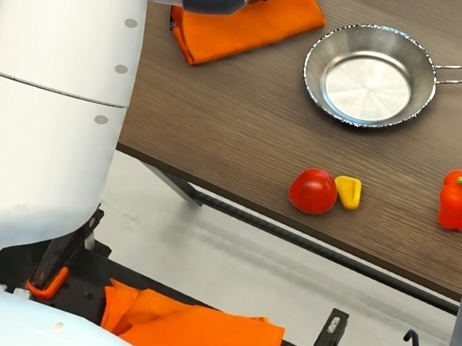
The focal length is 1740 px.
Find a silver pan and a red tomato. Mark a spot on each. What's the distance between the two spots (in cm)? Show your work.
Silver pan: at (363, 67), depth ≈ 181.3 cm
Red tomato: at (311, 191), depth ≈ 168.2 cm
Difference in the image plane ≈ 14.8 cm
Depth difference = 181.3 - 168.2 = 13.1 cm
Total distance = sqrt(difference in the image plane^2 + depth difference^2) = sqrt(14.8^2 + 13.1^2) = 19.8 cm
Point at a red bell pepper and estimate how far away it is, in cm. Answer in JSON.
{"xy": [457, 212], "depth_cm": 166.8}
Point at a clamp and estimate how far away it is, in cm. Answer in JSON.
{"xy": [338, 319], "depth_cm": 158.7}
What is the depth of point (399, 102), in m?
1.790
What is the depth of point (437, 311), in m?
2.498
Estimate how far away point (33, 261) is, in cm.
165.4
